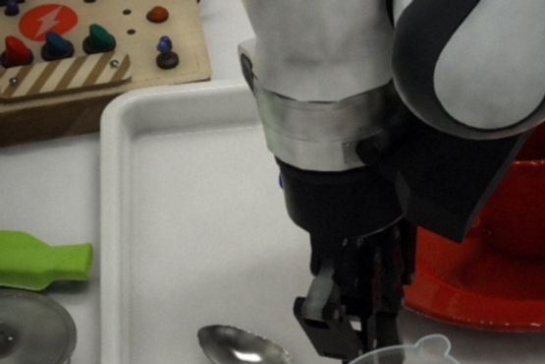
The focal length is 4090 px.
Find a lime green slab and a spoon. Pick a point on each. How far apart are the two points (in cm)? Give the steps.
Lime green slab: pixel (16, 268), depth ≈ 252.7 cm
Spoon: pixel (230, 355), depth ≈ 247.0 cm
Difference across the image ≈ 14.6 cm
Depth difference = 252.7 − 247.0 = 5.7 cm
Straight-line distance = √(difference across the image² + depth difference²) = √(14.6² + 5.7²) = 15.7 cm
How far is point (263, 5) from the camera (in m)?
2.242
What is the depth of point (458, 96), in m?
2.168
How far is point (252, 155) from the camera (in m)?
2.633
